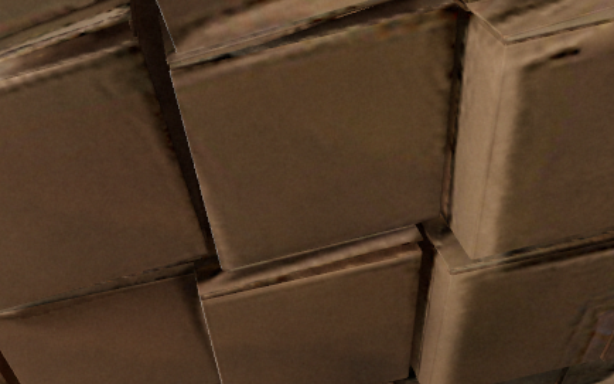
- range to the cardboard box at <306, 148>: 204 millimeters
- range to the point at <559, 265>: 256 millimeters
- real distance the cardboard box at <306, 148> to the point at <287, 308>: 75 millimeters
